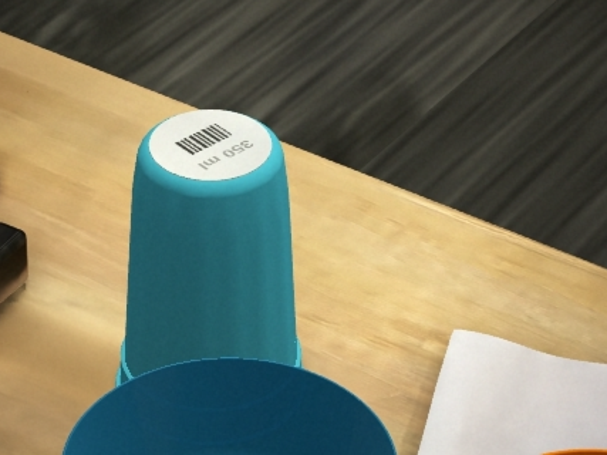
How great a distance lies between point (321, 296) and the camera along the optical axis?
1042mm

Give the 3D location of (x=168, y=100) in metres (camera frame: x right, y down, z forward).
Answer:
(-0.062, -0.058, 1.155)

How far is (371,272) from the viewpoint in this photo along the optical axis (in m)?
1.055

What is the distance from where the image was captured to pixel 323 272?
105.5cm

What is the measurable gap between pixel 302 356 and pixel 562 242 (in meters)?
1.798

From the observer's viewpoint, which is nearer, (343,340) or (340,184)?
(343,340)

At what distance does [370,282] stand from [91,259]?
0.386 feet

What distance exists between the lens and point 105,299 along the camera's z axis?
1.037m

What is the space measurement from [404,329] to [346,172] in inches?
4.36

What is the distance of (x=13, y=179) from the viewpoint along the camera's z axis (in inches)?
43.41

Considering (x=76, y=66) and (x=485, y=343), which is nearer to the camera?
(x=485, y=343)

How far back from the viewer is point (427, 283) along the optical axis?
1.050 m

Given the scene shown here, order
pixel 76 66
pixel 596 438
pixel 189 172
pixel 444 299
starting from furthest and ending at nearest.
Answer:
pixel 76 66, pixel 444 299, pixel 596 438, pixel 189 172

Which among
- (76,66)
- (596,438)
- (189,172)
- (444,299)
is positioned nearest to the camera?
(189,172)

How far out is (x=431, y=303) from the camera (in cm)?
103.9

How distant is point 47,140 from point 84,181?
1.42 inches

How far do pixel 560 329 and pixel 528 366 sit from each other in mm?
35

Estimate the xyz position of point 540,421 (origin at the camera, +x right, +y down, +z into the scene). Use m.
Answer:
(0.092, 0.075, 0.978)

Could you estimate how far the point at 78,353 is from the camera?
100.9 cm

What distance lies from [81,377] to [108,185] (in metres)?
0.129

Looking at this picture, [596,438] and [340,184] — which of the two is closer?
[596,438]

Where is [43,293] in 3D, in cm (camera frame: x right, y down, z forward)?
(-10.7, 2.7, 103.9)

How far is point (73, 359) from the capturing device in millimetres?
1006
